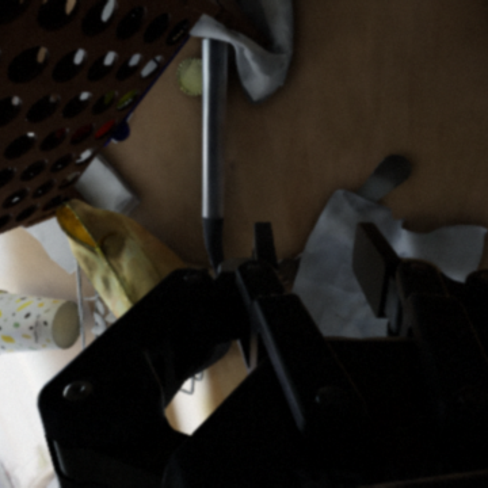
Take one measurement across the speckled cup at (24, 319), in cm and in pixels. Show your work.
True span ≈ 7.0 cm
Endpoints: (24, 295), (24, 352)
Span in the image = 352 - 295 = 57 px
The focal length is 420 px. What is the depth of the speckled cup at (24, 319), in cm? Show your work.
Depth = focal length · true span / span in the image = 420 · 7.0 / 57 = 51.6 cm
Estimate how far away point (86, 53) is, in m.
0.251
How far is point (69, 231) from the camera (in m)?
0.437
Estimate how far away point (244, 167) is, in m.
0.406
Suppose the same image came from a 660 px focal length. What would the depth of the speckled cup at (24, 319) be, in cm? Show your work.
Depth = focal length · true span / span in the image = 660 · 7.0 / 57 = 81.1 cm
